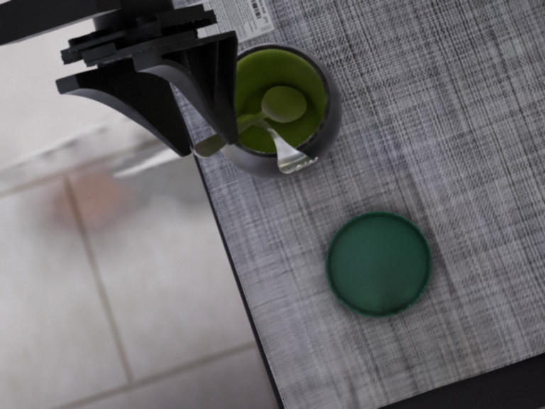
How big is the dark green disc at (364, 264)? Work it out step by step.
True size ≈ 8.8 cm
Endpoints: (325, 264), (432, 264)
Apparent size = 432 − 325 = 107 px
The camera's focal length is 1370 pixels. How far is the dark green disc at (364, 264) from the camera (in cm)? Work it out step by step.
Distance from the camera = focal length × true size ÷ apparent size = 1370 × 8.8 ÷ 107 = 112.7 cm
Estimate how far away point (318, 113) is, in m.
1.12
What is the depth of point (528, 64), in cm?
113.3
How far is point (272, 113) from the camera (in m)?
1.10
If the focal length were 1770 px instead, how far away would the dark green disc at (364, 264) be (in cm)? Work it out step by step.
Distance from the camera = focal length × true size ÷ apparent size = 1770 × 8.8 ÷ 107 = 145.6 cm
